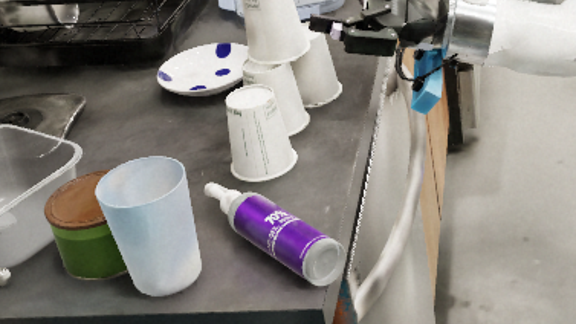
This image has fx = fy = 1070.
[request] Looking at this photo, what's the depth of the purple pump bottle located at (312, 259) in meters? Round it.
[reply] 1.0
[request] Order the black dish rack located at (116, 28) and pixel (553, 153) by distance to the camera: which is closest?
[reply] black dish rack located at (116, 28)
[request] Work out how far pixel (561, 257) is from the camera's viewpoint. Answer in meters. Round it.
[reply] 2.4
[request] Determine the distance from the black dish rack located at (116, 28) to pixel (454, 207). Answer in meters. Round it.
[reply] 1.2
